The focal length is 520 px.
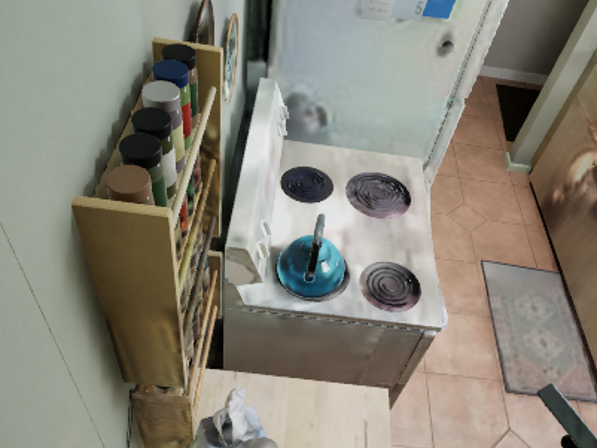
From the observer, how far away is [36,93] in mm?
414

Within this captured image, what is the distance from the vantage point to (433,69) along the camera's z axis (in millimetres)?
1817

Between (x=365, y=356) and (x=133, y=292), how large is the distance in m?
1.143

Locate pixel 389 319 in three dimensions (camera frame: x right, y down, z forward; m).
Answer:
(0.261, 0.275, 1.473)

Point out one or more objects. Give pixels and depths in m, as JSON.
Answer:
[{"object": "blue kettle", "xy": [304, 271], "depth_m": 1.437}, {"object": "tissue", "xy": [238, 430], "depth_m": 1.037}, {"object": "spice jar", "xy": [137, 192], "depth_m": 0.519}]

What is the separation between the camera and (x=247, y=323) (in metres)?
1.525

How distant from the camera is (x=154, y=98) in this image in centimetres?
61.0

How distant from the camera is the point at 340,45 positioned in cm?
178.1

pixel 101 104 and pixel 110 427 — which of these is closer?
pixel 101 104

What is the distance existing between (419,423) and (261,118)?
1.481 meters

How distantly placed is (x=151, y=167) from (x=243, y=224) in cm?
78.4

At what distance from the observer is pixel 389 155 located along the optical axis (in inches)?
78.36

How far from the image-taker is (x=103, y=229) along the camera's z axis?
0.523 m

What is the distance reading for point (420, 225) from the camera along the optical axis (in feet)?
5.745

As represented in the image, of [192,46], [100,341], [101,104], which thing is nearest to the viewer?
[101,104]

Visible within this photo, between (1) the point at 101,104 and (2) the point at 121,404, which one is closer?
(1) the point at 101,104

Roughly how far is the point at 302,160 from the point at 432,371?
1222 mm

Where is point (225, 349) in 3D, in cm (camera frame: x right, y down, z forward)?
(-23.1, 39.9, 163.3)
